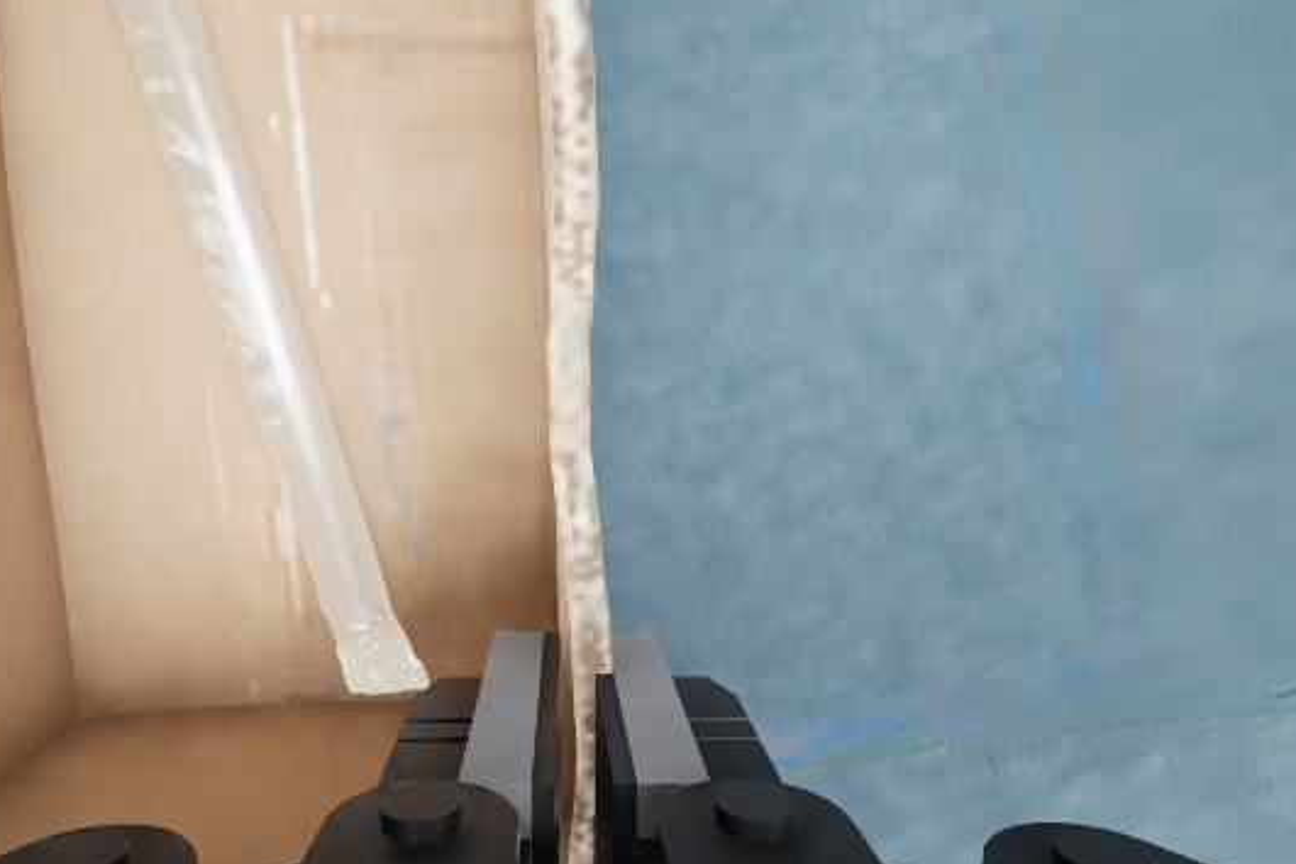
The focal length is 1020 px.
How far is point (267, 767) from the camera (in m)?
0.227
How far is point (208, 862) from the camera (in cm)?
19.3
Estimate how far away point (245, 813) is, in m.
0.209
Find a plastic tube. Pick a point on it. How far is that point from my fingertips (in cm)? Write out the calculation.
Where the fingertips would meet: at (575, 749), depth ≈ 10.1 cm
Plastic tube: at (167, 67), depth ≈ 21.4 cm
Ahead = object depth - fingertip depth = 21.4 - 10.1 = 11.3 cm
Right of the fingertips ≈ -8.3 cm
Down from the fingertips ≈ -11.6 cm
Distance = sqrt(ahead^2 + right^2 + down^2) = sqrt(11.3^2 + (-8.3)^2 + (-11.6)^2) = 18.2 cm
